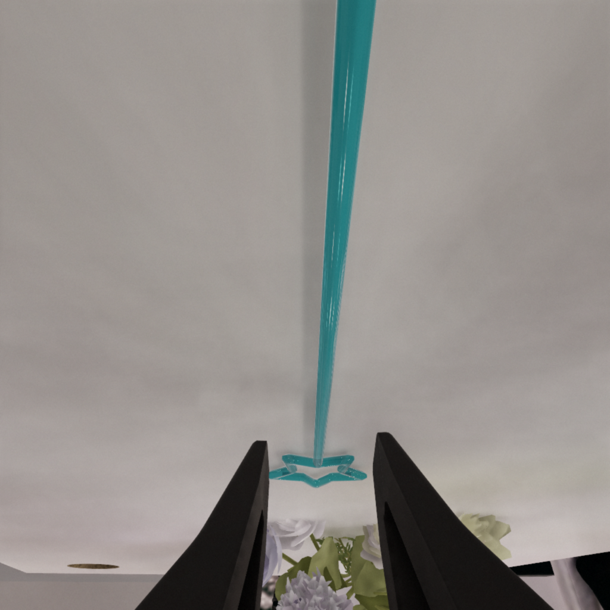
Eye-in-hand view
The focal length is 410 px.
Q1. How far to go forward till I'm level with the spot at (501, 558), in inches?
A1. roughly 2.7 inches

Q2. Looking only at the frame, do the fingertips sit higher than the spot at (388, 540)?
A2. yes

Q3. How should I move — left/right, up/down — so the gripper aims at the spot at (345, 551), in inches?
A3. 1.1 inches to the right, 10.0 inches down

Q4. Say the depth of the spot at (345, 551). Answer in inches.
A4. roughly 13.0 inches

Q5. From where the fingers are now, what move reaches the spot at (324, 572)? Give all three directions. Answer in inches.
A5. 0.4 inches to the right, 9.2 inches down, 3.4 inches forward

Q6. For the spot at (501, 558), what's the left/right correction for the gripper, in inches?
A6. 4.6 inches to the right

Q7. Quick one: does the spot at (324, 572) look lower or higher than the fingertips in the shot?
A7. lower

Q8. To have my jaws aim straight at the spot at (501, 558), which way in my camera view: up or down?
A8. down

